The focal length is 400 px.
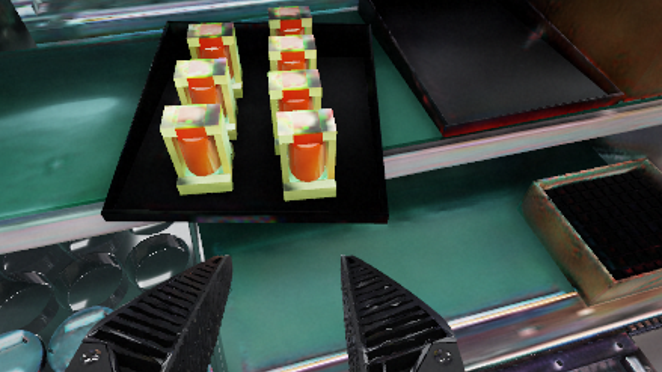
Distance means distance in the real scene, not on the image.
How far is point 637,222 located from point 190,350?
49.4 centimetres

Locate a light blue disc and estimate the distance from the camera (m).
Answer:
(14, 357), 0.330 m

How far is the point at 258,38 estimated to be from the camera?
351mm

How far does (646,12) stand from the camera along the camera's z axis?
30.7cm

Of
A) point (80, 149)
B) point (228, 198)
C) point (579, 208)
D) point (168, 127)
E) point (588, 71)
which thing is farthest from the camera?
point (579, 208)

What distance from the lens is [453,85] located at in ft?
1.117

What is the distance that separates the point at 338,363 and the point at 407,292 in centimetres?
27.3

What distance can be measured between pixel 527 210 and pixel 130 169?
0.417 meters

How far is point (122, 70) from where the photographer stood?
0.351 m

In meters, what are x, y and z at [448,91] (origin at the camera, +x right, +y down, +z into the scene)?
(0.096, -0.078, 0.335)

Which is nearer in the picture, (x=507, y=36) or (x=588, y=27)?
(x=588, y=27)

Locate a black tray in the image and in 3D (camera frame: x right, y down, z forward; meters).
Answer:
[484, 68], at (0.134, -0.103, 0.358)

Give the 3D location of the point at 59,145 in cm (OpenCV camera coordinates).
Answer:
(-19.6, -2.9, 28.8)

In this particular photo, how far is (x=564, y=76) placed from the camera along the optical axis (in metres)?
0.353

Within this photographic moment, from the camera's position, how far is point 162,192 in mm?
256

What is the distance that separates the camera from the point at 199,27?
29.2 cm

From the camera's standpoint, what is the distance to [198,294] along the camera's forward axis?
0.123 m

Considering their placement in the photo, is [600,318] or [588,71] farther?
[600,318]

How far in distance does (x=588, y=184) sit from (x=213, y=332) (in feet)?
1.588

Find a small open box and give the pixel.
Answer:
(590, 288)

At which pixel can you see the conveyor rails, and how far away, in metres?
[563,317], 0.402 metres

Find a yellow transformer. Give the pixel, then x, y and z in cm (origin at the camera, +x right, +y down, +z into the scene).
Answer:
(199, 142), at (-7.4, -2.5, 22.7)
